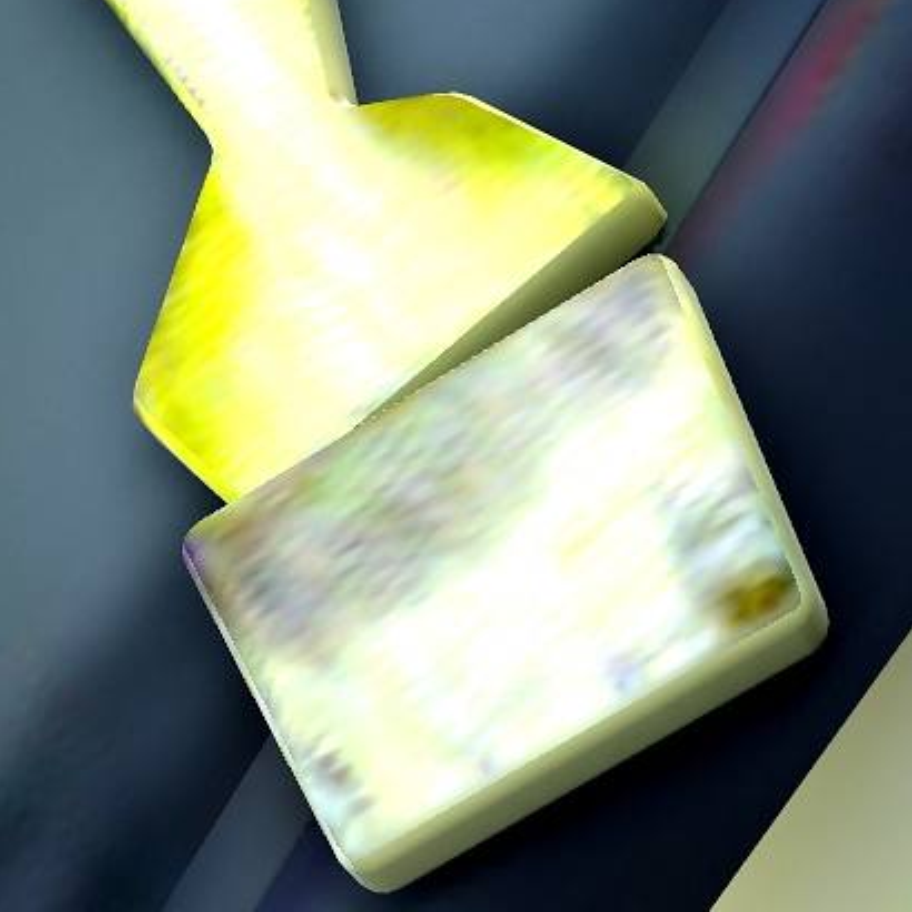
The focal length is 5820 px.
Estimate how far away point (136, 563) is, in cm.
70.4
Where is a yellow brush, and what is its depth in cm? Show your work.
Location: (430, 601)
Edges: (167, 447), (629, 260)
Size in pixels = √((629 - 167)² + (447 - 260)²) = 498 px
Real size ≈ 5.9 cm
Distance = focal length × real size / size in pixels = 5820 × 5.9 / 498 = 69.0 cm
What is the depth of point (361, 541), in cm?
67.4
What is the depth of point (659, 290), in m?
0.674
